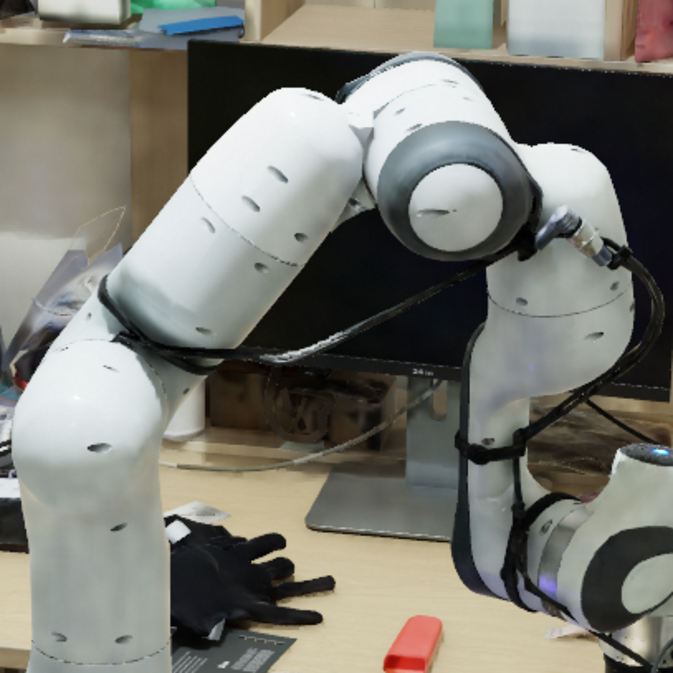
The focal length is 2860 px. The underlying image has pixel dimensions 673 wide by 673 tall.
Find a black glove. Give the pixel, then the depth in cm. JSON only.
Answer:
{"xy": [224, 561], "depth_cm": 290.7}

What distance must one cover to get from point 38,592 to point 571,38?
1.133 meters

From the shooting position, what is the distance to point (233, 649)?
9.202ft

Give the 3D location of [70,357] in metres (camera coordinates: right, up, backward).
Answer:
(-0.200, -0.016, -2.149)

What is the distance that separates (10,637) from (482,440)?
0.722 metres

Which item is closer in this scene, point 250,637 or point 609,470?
point 250,637

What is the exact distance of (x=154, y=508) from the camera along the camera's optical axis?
217.5 cm

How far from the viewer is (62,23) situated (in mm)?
3252

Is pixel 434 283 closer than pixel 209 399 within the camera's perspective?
Yes

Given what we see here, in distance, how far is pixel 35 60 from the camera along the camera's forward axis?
3.484m

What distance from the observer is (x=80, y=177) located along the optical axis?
3.519 meters

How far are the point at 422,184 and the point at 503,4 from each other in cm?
124.4

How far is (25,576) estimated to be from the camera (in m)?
2.979

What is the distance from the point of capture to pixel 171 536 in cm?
288.8

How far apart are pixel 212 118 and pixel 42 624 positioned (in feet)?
3.168

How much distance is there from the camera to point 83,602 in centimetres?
219.2

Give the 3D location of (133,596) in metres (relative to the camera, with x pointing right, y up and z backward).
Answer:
(-0.157, -0.200, -2.200)

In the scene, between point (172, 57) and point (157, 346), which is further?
point (172, 57)

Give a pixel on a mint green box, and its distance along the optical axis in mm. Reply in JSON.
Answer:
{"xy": [460, 12], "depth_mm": 3133}
